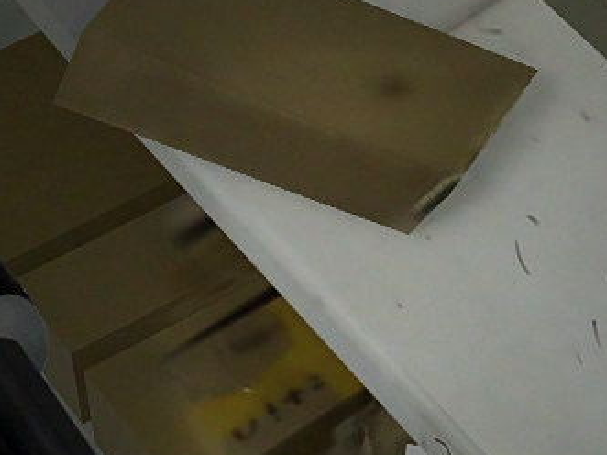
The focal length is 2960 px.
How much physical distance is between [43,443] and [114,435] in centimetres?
95.0

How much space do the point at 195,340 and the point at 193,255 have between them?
10.9 centimetres

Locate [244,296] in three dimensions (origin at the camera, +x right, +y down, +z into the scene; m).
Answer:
(-0.060, 0.070, 3.006)

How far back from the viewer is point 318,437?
9.652 ft

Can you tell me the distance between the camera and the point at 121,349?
301.6 centimetres

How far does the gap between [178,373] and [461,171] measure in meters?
0.511

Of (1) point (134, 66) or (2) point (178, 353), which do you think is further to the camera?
(2) point (178, 353)

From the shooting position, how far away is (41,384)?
2.070 m

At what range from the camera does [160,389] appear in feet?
9.636

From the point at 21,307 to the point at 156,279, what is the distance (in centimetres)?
86.6

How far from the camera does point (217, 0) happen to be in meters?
2.695

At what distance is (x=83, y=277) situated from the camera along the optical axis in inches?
119.31

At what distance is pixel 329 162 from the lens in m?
2.594

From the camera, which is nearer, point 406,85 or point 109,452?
point 406,85

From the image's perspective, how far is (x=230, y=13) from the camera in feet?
8.807

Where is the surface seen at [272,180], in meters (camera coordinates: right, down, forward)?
(-0.028, -0.041, 2.616)
